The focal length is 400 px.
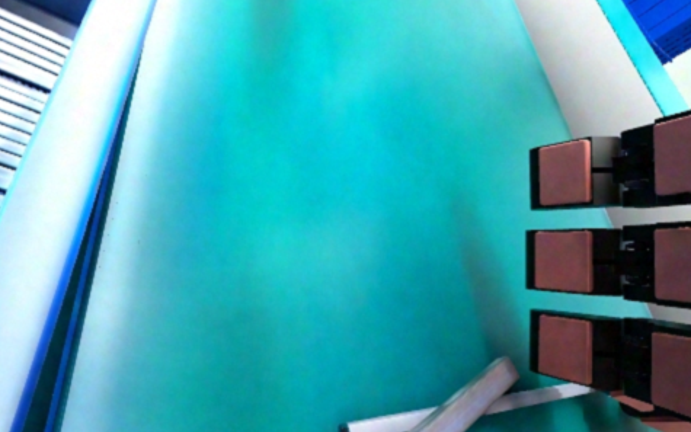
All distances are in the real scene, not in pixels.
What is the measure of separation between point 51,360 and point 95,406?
2.355 ft

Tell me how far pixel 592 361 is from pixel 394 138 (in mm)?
127

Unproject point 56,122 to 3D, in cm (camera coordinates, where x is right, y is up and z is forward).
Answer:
(-7.4, 2.4, 9.7)

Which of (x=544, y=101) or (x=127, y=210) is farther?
(x=544, y=101)

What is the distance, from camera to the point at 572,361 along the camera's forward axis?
163 mm

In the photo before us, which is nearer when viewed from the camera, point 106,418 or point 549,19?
point 106,418

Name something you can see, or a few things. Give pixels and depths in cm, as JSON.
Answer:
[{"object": "silver metal bar", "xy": [432, 429], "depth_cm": 12.7}]

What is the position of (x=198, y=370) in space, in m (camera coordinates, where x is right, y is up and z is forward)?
(-0.039, -0.041, 0.101)

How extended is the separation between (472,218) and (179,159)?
0.155m

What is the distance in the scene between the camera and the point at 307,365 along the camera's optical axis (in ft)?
0.401

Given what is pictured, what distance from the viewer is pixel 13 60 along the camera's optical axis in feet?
0.803

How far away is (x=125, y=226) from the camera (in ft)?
0.347

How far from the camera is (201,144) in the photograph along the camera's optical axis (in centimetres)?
13.4

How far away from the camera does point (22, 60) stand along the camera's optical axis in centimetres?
24.9

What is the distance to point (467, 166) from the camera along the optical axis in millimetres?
246

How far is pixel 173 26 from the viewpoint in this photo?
15.0cm

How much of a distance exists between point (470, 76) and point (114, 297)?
28.9 cm

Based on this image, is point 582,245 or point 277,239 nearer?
point 277,239
